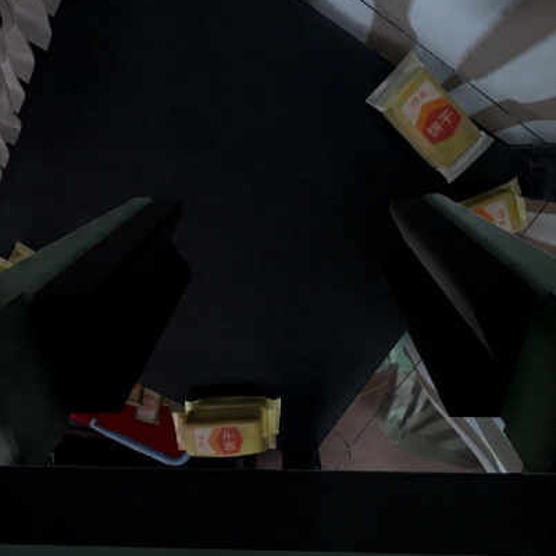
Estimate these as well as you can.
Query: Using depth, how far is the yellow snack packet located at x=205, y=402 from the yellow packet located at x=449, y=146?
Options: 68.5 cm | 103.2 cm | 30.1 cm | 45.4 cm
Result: 30.1 cm
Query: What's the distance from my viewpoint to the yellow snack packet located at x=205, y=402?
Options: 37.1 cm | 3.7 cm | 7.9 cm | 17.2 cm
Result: 37.1 cm
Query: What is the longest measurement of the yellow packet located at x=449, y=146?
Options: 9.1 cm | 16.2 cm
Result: 9.1 cm
